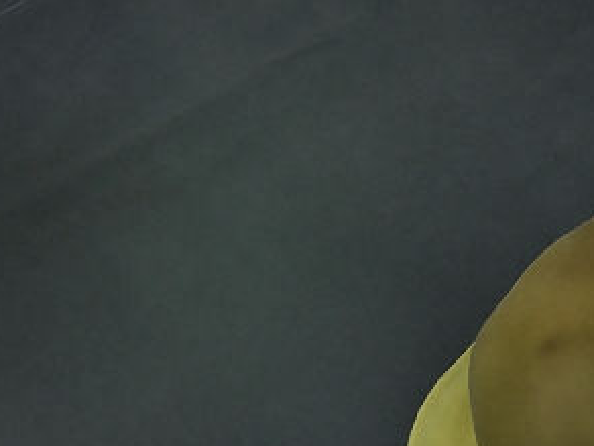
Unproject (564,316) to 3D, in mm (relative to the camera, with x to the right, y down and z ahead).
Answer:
(37, 13, 330)

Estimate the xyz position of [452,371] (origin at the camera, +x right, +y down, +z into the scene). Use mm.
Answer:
(25, 23, 379)

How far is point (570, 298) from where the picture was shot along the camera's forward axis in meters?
0.33

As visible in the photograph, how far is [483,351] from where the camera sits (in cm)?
34.5

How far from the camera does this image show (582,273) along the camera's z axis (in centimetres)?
33.1

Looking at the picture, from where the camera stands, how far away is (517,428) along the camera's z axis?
1.097ft

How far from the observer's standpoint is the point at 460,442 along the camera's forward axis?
1.223 ft

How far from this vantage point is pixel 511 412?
33.5 centimetres

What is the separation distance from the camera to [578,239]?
0.34 m

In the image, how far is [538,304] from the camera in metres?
0.34

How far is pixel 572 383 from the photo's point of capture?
12.87 inches
